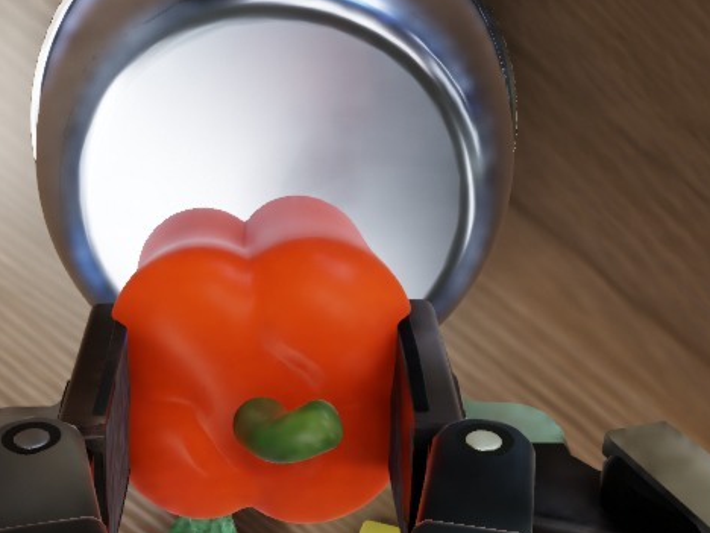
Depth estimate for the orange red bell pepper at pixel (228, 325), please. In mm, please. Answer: 159mm
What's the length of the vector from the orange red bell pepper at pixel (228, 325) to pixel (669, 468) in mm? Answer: 62mm
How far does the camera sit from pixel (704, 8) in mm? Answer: 278mm
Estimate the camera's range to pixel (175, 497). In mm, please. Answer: 166mm
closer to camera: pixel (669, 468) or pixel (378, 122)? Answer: pixel (669, 468)
